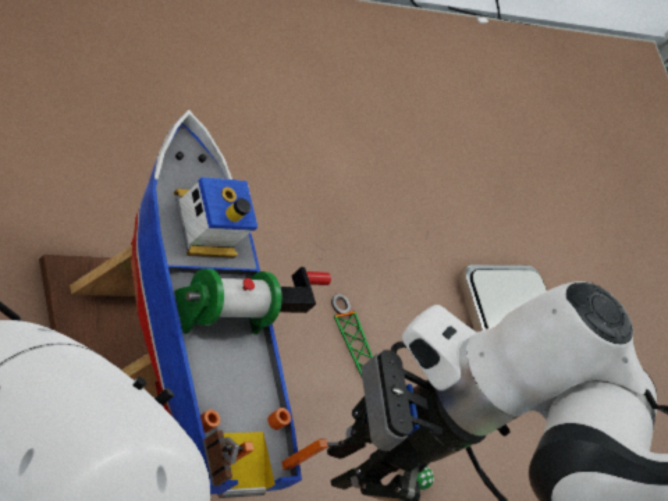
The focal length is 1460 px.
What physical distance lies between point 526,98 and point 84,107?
31.47 inches

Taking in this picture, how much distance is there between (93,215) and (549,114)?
0.876m

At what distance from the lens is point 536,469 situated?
1.287 metres

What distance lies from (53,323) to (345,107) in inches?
24.18

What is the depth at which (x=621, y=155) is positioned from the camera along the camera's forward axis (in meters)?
2.353

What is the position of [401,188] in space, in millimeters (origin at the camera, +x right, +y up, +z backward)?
(93, 86, -2015)

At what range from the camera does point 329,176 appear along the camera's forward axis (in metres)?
1.943

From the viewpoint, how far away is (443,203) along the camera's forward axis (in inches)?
80.76

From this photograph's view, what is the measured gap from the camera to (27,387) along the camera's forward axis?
0.704 m

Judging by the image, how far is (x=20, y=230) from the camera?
5.315 feet

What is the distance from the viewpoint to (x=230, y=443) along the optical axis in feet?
4.389

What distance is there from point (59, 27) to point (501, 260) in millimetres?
705

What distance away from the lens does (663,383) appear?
2.159 meters

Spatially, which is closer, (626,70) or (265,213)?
(265,213)

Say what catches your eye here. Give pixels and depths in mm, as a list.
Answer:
- drum (223, 302): 1410 mm
- boat superstructure (231, 220): 1456 mm
- crank (298, 298): 1485 mm

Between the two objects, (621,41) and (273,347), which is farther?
(621,41)

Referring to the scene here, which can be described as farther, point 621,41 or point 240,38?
point 621,41

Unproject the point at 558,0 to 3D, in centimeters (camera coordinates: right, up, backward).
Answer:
(37.7, 41.9, -245.1)
